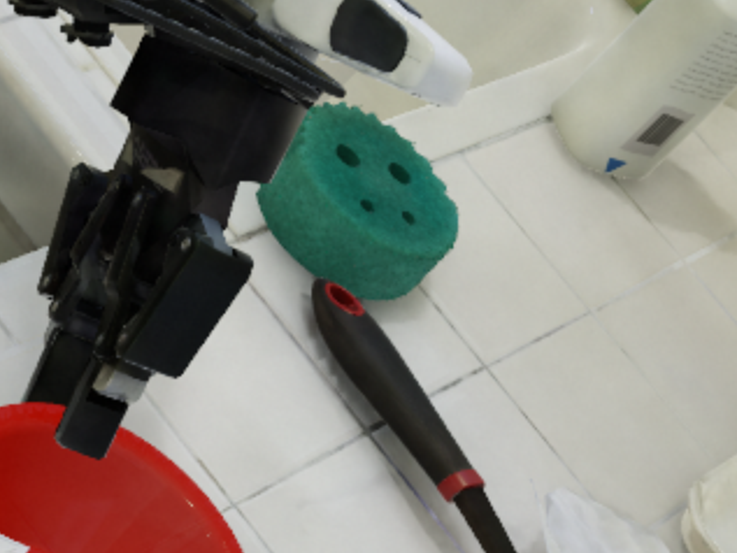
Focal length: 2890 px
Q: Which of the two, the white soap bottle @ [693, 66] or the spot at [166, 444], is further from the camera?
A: The white soap bottle @ [693, 66].
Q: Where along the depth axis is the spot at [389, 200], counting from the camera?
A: Approximately 1.41 meters.
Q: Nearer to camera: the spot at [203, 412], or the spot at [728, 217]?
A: The spot at [203, 412].
